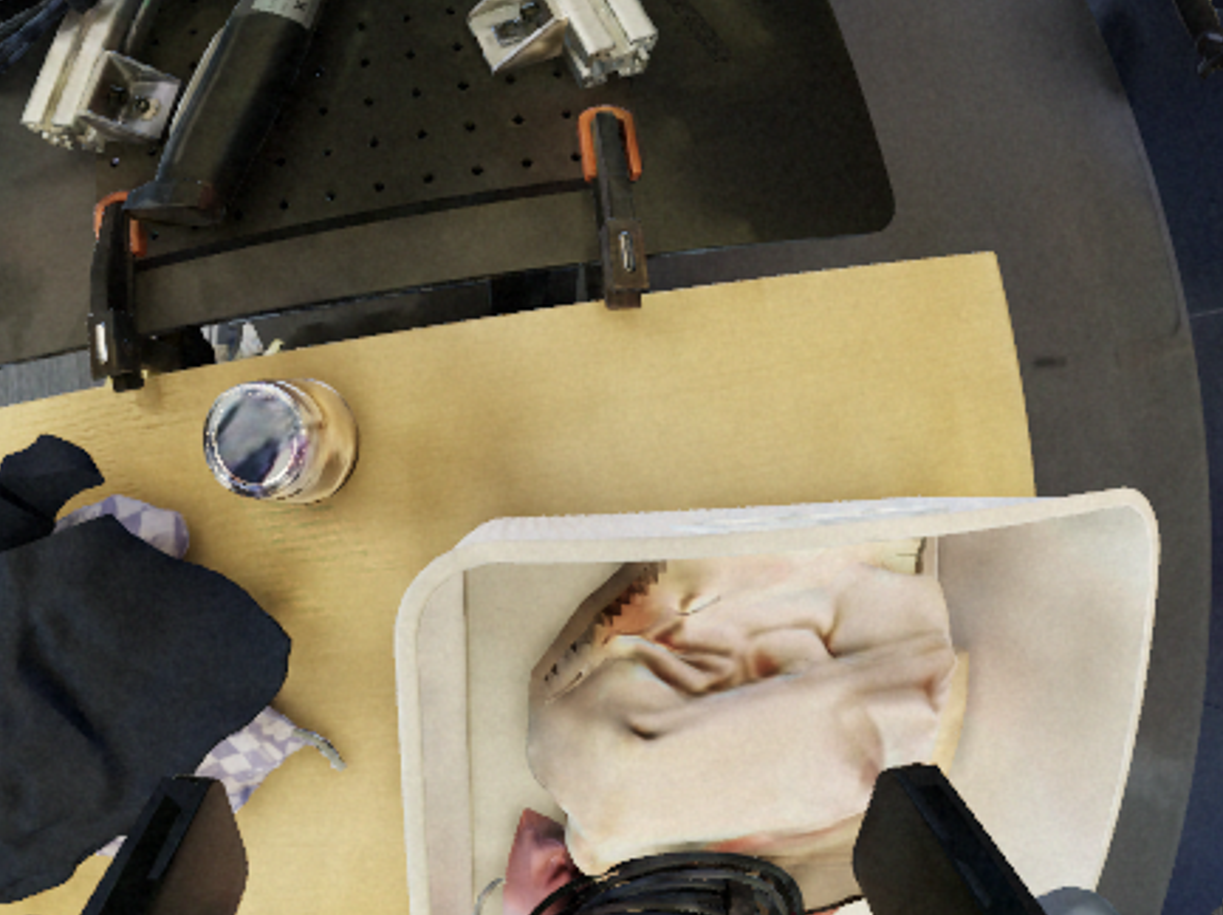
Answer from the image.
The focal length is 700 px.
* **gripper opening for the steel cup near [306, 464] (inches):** 2
